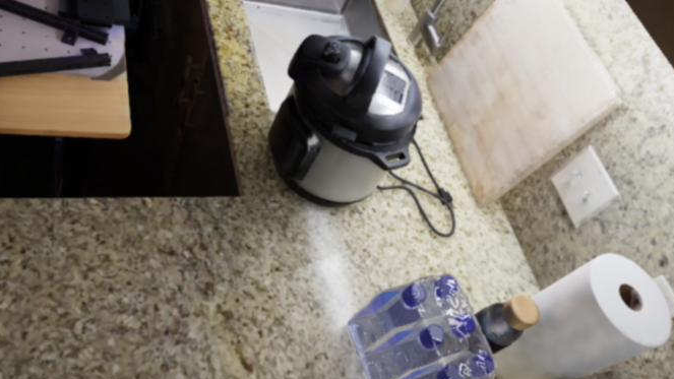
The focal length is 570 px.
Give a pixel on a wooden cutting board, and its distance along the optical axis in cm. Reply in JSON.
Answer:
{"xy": [518, 75], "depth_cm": 119.3}

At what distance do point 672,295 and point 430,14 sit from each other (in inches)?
33.34

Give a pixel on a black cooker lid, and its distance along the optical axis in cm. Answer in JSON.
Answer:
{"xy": [380, 105], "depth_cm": 94.7}

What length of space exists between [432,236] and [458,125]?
0.307 meters

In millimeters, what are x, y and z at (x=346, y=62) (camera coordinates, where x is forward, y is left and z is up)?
(958, -16, 213)

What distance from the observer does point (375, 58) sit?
0.926 m

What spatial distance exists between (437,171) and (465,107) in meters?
0.168

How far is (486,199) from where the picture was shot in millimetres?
1246

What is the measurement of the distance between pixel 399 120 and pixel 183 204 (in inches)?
15.52

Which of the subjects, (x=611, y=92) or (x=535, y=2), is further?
(x=535, y=2)

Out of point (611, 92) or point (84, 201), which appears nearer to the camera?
point (84, 201)

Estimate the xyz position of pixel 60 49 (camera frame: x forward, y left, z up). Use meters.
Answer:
(1.145, 0.553, 0.281)

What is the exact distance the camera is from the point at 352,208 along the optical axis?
112.3 cm

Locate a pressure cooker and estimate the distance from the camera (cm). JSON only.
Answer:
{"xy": [296, 128], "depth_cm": 96.3}

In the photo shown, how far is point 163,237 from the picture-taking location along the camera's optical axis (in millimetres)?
932

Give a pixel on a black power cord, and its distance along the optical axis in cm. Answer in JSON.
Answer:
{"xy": [442, 195], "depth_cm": 122.3}

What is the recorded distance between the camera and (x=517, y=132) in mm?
1185

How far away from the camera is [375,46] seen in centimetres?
94.4

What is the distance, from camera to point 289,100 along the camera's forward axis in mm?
981

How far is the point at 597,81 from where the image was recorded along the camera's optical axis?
1042 millimetres

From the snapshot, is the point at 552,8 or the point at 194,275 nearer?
the point at 194,275
